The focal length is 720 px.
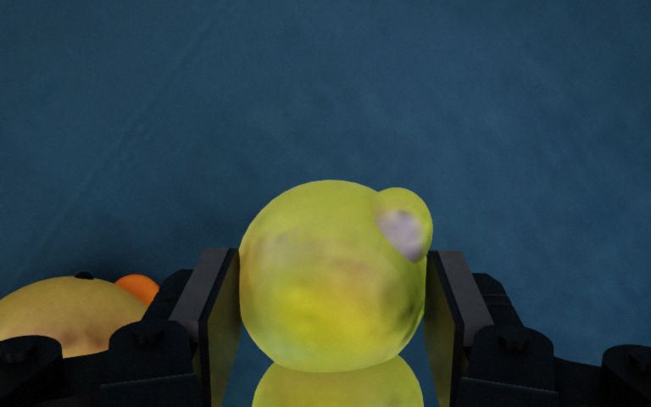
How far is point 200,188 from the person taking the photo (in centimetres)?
31.8

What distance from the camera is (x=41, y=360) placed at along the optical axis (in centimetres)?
10.5

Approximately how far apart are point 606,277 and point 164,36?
0.726ft

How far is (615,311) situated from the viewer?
331 mm

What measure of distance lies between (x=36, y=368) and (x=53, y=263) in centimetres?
24.2

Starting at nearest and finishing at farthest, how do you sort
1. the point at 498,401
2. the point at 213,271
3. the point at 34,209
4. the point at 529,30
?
the point at 498,401
the point at 213,271
the point at 529,30
the point at 34,209

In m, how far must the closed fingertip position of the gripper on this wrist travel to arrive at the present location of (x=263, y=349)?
0.02

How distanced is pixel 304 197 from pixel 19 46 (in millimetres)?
201

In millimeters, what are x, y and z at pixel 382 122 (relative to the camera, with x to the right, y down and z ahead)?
(24, -35, 307)

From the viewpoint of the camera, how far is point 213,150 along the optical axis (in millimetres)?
313

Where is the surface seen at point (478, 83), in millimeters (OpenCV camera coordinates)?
(64, -50, 301)

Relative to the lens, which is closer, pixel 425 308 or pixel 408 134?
pixel 425 308

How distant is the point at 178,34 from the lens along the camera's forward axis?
298 millimetres

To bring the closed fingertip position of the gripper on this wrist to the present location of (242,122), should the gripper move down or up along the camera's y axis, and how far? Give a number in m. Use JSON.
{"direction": "up", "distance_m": 0.055}

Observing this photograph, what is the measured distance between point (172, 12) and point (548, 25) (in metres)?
0.15

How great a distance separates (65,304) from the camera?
0.27 meters

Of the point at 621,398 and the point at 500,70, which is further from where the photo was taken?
the point at 500,70

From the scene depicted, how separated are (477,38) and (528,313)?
0.419ft

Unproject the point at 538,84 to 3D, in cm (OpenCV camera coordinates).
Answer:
(8.9, -5.0, 30.1)

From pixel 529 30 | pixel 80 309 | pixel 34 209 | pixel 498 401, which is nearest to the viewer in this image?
pixel 498 401

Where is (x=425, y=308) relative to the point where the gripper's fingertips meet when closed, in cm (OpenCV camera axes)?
(2.0, 0.2, 0.4)

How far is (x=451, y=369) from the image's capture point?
4.82 inches

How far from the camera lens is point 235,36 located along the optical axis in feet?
0.98

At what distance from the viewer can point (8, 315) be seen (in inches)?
10.57

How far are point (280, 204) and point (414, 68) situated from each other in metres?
0.16

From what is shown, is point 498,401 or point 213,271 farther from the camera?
point 213,271

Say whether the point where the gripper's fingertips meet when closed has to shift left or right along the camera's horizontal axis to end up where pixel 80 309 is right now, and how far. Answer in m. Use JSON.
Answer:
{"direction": "left", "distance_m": 0.094}
